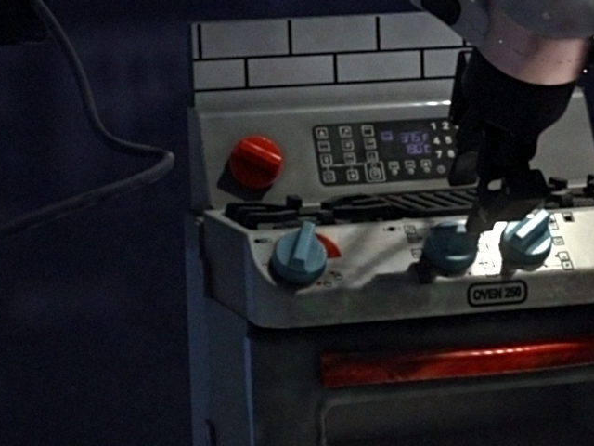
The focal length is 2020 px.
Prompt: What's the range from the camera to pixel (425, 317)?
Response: 5.1 feet

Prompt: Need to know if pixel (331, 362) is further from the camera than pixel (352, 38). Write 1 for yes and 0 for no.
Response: 0

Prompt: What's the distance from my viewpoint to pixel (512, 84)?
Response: 4.4 feet

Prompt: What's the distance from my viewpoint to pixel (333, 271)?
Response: 4.9 feet

